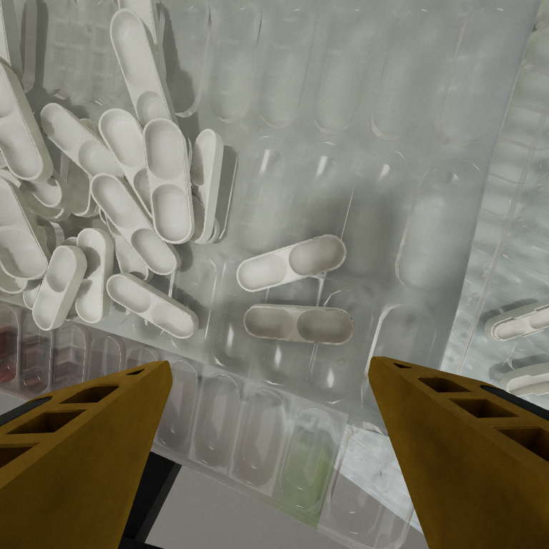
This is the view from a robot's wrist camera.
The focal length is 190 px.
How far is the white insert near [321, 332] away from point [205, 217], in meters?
Just about 0.094 meters.
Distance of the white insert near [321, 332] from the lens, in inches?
I'd say 4.3 inches.
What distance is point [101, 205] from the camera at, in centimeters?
Its depth is about 10.6 centimeters.
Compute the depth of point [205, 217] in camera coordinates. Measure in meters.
I'd estimate 0.106 meters.
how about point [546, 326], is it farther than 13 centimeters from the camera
yes
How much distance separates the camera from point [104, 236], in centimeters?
Roughly 11.7 centimeters.
